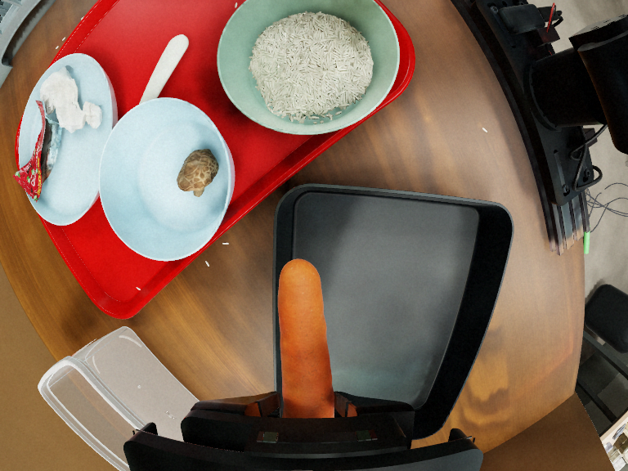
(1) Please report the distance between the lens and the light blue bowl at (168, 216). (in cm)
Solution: Maybe 22.5 centimetres.
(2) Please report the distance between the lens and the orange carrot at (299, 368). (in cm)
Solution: Maybe 11.1 centimetres.
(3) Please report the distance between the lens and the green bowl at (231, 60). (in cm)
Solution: Maybe 16.4 centimetres.
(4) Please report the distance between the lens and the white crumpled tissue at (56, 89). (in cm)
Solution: Maybe 17.6 centimetres.
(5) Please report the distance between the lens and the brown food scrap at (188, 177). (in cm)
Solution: Maybe 18.8 centimetres.
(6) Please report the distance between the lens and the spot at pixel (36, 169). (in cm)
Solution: Maybe 19.7 centimetres.
